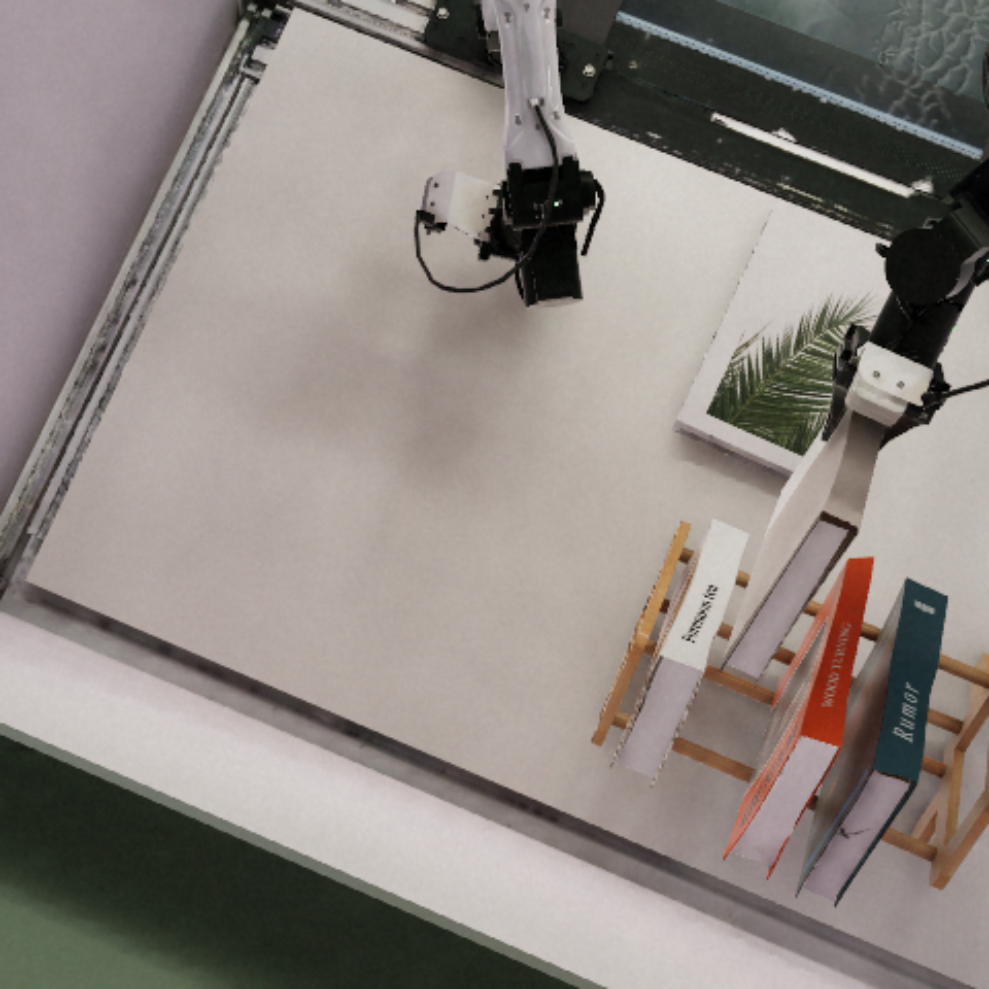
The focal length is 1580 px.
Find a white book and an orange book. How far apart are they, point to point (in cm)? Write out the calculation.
White book: pixel (699, 596), depth ≈ 144.5 cm
Orange book: pixel (827, 650), depth ≈ 140.0 cm
Difference in the image plane ≈ 11.7 cm
Depth difference = 144.5 − 140.0 = 4.5 cm
Distance = √(difference in the image plane² + depth difference²) = √(11.7² + 4.5²) = 12.5 cm
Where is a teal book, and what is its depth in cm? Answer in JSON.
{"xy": [874, 738], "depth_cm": 134.8}
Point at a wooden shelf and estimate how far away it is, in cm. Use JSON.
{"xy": [985, 683], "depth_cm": 155.2}
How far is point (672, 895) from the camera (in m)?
1.633
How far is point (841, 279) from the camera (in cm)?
167.9
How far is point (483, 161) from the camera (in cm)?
174.7
